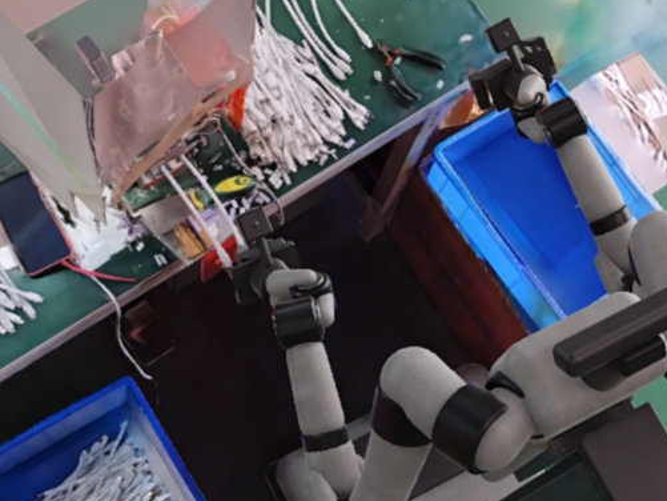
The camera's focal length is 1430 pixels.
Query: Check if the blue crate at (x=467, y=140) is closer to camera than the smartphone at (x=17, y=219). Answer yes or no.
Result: No
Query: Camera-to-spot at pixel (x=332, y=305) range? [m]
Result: ~1.94m
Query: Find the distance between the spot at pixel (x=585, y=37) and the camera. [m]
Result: ~3.31m
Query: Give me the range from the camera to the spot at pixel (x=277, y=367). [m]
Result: ~2.97m
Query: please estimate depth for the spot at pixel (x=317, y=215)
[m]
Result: ~3.08m
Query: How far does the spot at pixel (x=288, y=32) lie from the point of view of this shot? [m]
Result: ~2.38m
